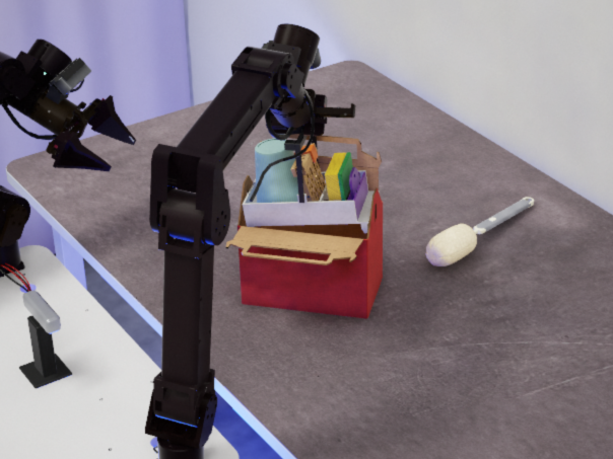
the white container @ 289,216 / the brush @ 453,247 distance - 0.30 m
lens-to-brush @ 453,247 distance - 2.30 m
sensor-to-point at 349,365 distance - 2.13 m
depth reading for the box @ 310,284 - 2.21 m
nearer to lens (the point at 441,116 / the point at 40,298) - The point at 40,298
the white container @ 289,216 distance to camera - 2.17 m
